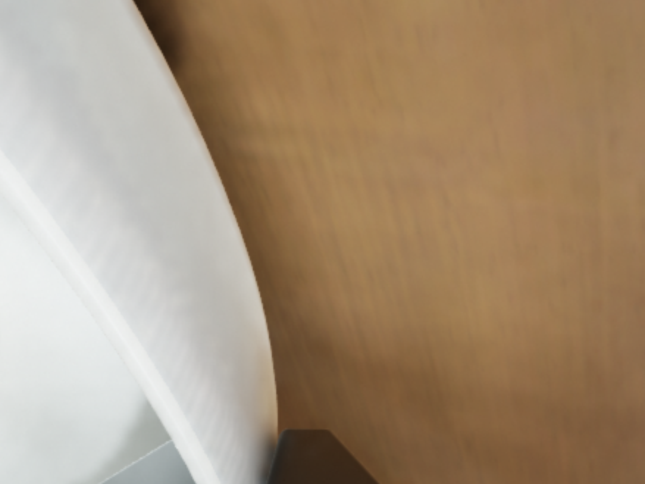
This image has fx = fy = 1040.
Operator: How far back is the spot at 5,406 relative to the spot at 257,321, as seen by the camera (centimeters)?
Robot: 4.7 centimeters.
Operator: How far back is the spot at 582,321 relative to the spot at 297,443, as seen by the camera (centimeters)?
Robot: 3.0 centimeters.
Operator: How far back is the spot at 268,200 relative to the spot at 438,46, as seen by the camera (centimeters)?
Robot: 2.3 centimeters.
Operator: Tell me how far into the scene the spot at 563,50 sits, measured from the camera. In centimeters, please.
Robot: 8.1 centimeters.
